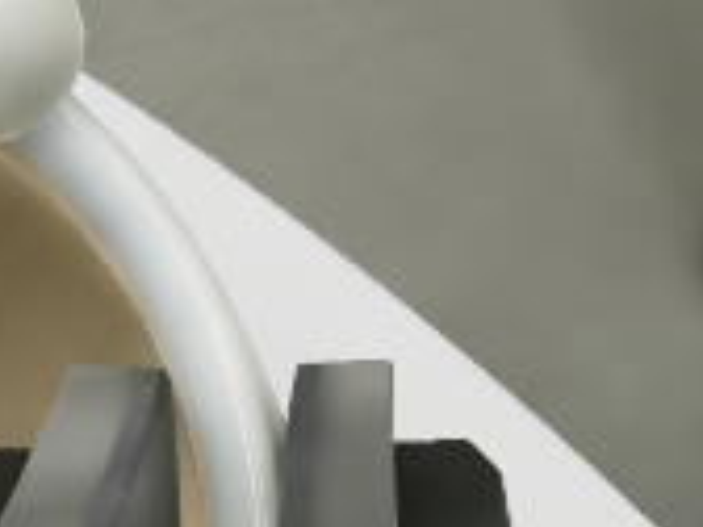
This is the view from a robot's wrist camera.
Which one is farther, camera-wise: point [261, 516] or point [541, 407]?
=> point [541, 407]
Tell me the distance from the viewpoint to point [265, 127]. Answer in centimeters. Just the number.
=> 106.2
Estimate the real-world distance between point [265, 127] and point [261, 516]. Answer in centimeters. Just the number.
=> 93.9
